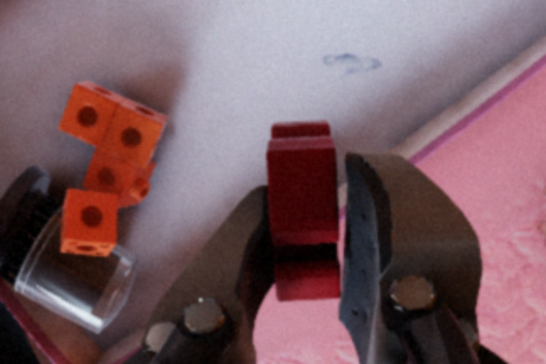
Question: Is the clear cup black filter at x=0, y=238 located at the right of the gripper, in this picture? (yes/no)
Answer: No.

Question: What's the range from the camera to the clear cup black filter at x=0, y=238? Use m. Roughly is fine.
Answer: 0.16 metres.

